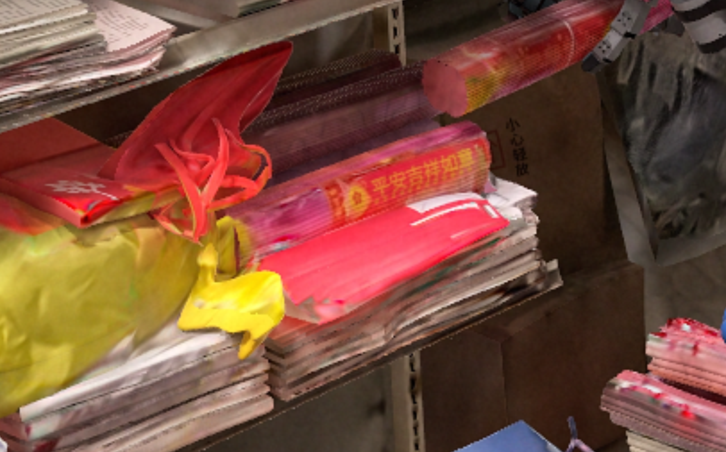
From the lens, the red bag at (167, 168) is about 2.82 m away.
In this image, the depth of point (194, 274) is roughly 2.87 m.
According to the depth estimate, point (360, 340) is 3.00 m from the camera.
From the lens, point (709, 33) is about 3.05 m away.
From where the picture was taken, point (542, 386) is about 4.08 m away.
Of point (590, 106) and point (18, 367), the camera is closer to point (18, 367).
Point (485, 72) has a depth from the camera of 3.15 m.
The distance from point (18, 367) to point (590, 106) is 1.65 m.
